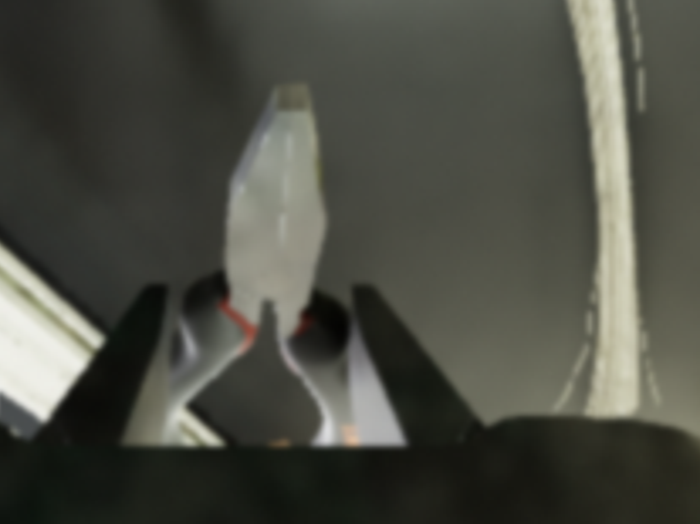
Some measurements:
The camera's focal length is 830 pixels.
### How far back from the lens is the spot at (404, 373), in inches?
4.8 in

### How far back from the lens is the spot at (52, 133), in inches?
9.9 in

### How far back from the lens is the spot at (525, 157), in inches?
11.7 in

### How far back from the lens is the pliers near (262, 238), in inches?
4.5 in

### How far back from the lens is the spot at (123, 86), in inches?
9.4 in

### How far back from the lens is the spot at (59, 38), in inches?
8.7 in

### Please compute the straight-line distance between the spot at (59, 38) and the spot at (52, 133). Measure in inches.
1.5 in

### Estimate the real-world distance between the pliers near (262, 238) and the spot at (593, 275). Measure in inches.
11.0 in

